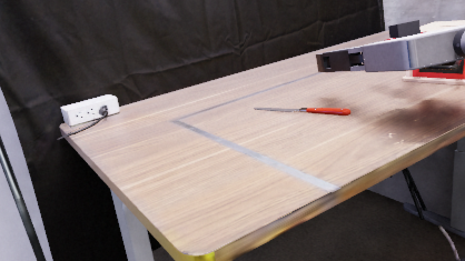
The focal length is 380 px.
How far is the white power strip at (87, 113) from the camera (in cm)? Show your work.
True size ≈ 14.7 cm
Edge pixels: (64, 121), (117, 104)
Apparent size = sqrt((117 - 64)^2 + (121 - 104)^2) = 56 px
Depth = focal length * true size / apparent size = 380 * 14.7 / 56 = 99.8 cm
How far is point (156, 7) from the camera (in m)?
1.090
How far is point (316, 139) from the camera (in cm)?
64.8
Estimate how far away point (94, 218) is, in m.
1.125
